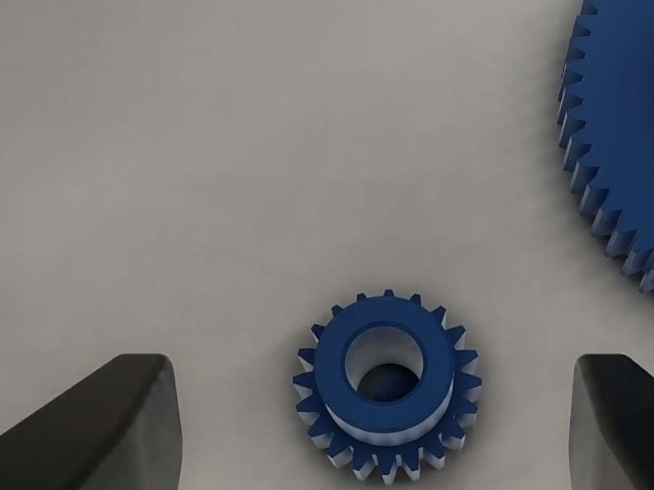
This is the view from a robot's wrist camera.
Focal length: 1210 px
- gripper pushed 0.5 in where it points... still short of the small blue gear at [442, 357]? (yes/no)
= yes
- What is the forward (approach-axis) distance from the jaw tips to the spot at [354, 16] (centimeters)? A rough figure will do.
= 8
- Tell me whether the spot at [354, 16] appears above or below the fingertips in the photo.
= above
